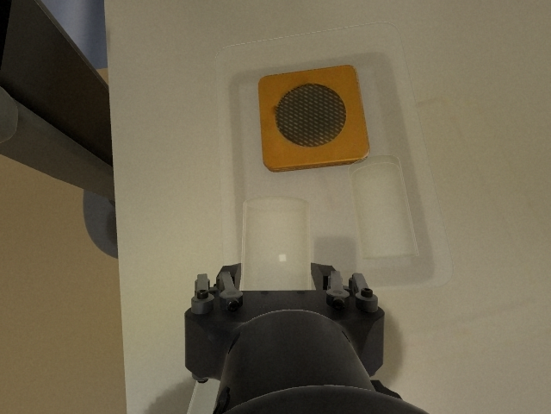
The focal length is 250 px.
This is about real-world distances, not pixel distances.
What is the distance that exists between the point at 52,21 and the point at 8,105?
0.20 m

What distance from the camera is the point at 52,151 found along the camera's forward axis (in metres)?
0.41

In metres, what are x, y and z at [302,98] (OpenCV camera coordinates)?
(0.039, -0.157, 0.357)

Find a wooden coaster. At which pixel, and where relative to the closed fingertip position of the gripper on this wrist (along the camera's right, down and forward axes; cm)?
[312,128], offset (5.1, -16.6, 11.5)

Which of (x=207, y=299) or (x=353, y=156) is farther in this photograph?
(x=353, y=156)

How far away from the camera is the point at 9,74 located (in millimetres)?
299

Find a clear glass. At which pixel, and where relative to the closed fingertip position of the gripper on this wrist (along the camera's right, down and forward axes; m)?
[377,235], offset (0.112, -0.024, 0.039)

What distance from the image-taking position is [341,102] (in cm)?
35.0

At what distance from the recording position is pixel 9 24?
30.4 centimetres

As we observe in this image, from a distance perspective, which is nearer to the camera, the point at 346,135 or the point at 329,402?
the point at 329,402

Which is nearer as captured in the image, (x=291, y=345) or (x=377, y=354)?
(x=291, y=345)

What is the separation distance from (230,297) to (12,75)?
0.41 metres

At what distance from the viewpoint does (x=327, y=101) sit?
1.156 ft

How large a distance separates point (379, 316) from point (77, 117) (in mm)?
537

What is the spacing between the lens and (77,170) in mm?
497

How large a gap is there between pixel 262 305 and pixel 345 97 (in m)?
0.33

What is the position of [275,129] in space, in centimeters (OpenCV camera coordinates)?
(0.1, -11.0, 35.0)

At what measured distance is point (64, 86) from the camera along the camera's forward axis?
394 mm

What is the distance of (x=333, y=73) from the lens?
35.9 cm
